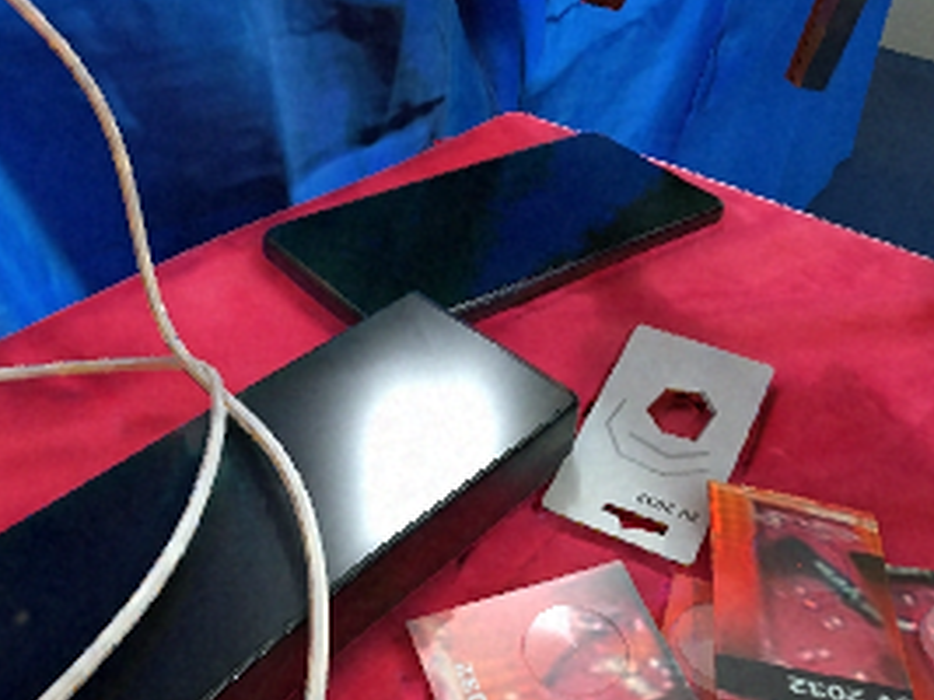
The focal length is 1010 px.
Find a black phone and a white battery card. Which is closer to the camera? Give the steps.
Black phone: at (571, 229), depth ≈ 37.4 cm
White battery card: at (659, 491), depth ≈ 26.6 cm
Comparison: 26.6 < 37.4
Closer to the camera: white battery card
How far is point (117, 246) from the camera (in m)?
0.39
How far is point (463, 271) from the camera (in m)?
0.34
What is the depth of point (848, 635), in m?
0.23
